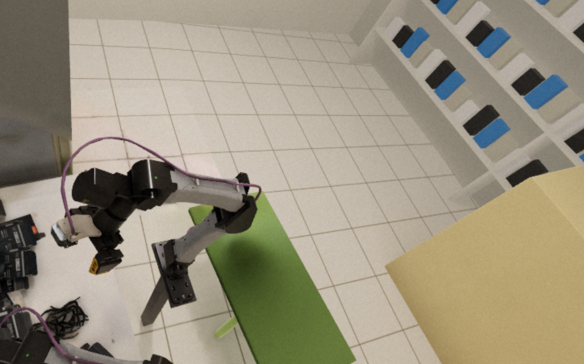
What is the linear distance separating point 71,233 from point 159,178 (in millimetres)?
189

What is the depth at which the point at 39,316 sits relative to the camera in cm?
63.0

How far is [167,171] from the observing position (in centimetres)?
69.6

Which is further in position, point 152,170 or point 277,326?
point 277,326

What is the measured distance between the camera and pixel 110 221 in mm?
697

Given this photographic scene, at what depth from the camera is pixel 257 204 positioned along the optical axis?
161.6 cm

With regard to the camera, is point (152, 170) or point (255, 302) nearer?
point (152, 170)

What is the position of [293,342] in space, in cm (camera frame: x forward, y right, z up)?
(133.0, -0.9, -57.1)

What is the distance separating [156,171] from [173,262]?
372 millimetres

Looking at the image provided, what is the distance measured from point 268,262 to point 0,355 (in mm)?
967

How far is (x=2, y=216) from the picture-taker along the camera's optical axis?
93.0 cm

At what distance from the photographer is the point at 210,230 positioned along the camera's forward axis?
2.922ft

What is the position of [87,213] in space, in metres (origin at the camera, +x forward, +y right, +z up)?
(0.720, -0.427, -0.065)

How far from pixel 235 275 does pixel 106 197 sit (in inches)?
31.51

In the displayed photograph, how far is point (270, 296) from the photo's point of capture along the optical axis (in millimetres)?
1391

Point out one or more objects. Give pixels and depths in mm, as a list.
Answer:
- green bench [276,282]: 1439 mm

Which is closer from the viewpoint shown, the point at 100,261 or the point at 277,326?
the point at 100,261

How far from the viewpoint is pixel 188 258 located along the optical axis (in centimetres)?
96.9
